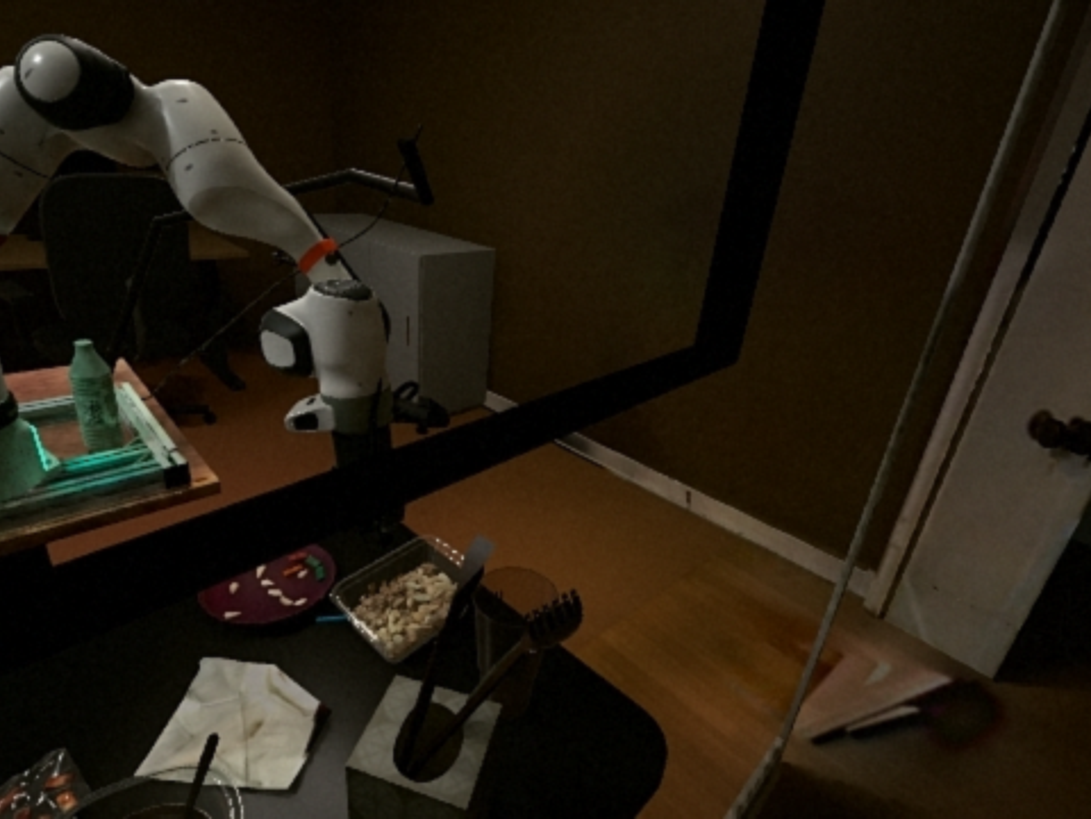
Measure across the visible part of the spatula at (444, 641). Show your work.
Physical span ≈ 22.3 cm
Opposite edges: (400, 755), (484, 539)
Span in the image = √((484 − 400)² + (755 − 539)²) = 232 px
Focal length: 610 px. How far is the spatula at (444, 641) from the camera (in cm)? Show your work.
Distance = focal length × physical span / span in the image = 610 × 22.3 / 232 = 58.6 cm
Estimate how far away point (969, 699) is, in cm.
173.9
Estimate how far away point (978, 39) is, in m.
1.56
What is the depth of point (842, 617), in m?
2.01
